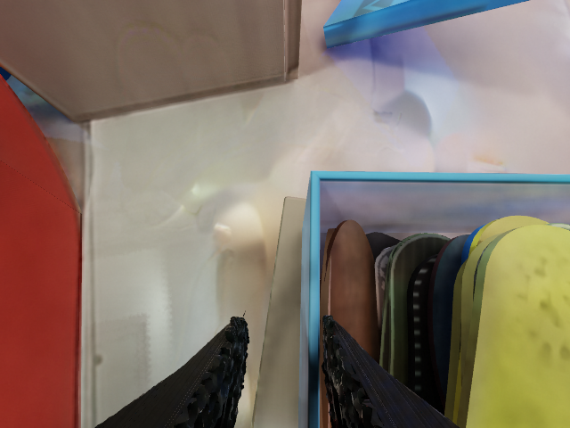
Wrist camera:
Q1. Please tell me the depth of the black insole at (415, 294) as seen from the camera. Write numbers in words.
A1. One hundred forty-six millimetres

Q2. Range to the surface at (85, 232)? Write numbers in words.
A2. Three hundred nineteen millimetres

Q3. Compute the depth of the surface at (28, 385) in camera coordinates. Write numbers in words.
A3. Two hundred seventy millimetres

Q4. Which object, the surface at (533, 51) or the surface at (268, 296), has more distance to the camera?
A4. The surface at (533, 51)

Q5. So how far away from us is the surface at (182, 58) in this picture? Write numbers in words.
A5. Three hundred nine millimetres

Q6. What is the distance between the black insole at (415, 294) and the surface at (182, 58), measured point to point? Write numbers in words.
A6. Three hundred fifty-two millimetres

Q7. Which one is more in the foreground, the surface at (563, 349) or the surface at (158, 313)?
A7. The surface at (563, 349)

